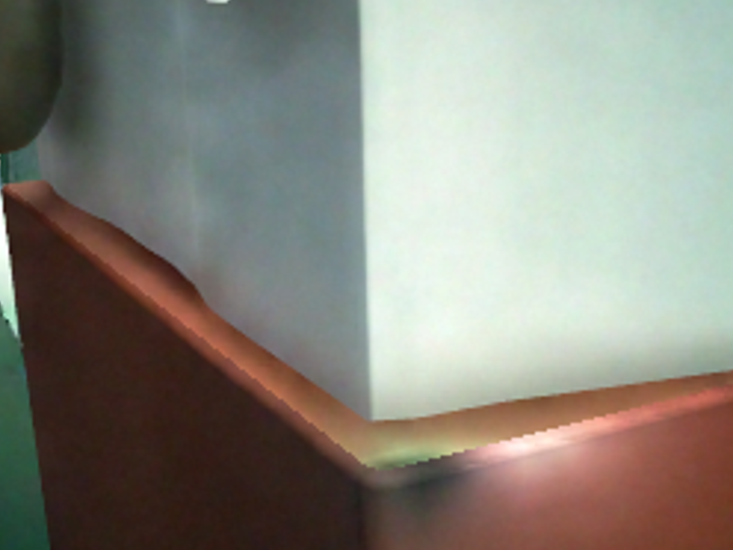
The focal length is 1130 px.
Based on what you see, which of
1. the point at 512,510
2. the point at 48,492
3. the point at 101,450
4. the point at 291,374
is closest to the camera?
the point at 512,510

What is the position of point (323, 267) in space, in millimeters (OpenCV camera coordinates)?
(-6, -1, 161)

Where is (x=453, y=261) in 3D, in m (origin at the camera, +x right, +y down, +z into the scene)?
(0.012, -0.002, 0.153)

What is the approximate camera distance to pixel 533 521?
151mm

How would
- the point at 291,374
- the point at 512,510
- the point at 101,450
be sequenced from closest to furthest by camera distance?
the point at 512,510 → the point at 291,374 → the point at 101,450

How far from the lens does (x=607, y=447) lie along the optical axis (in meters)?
0.154

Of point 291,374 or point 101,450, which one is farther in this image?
point 101,450

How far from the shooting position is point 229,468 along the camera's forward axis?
18.6 centimetres

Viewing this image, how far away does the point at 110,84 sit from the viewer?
268mm

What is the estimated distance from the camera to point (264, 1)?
0.166 m

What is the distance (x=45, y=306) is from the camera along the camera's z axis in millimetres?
310

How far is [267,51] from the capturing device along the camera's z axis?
168 millimetres

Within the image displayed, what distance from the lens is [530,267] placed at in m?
0.157

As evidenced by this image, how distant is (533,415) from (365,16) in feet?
0.191

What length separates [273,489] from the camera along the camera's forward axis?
0.168 metres

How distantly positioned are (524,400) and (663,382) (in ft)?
0.072

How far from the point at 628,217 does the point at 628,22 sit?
0.026 meters

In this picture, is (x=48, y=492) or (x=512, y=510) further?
(x=48, y=492)

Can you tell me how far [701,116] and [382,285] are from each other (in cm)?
5.1

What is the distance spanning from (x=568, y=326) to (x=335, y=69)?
0.049 metres

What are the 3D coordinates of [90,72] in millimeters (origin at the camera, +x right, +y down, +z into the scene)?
(-68, -50, 281)
